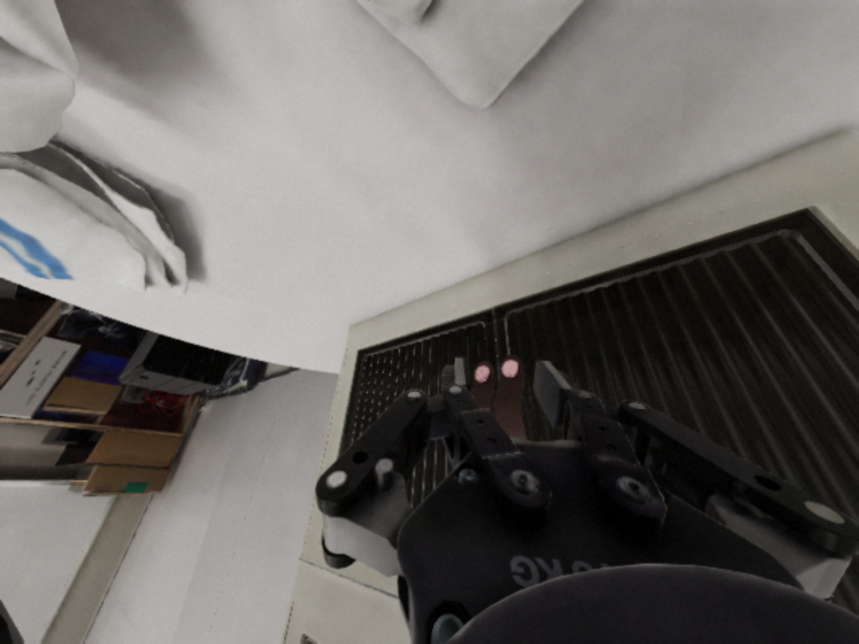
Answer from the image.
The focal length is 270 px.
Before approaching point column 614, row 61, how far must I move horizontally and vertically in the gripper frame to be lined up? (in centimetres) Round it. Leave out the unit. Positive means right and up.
5, 17

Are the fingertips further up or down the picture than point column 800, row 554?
Up

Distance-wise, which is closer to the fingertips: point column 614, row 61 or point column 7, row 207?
point column 614, row 61

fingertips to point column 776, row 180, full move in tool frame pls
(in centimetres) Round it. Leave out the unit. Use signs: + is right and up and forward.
17, 12, 4

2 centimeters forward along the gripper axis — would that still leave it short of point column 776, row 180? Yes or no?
Yes

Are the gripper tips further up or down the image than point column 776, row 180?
Down

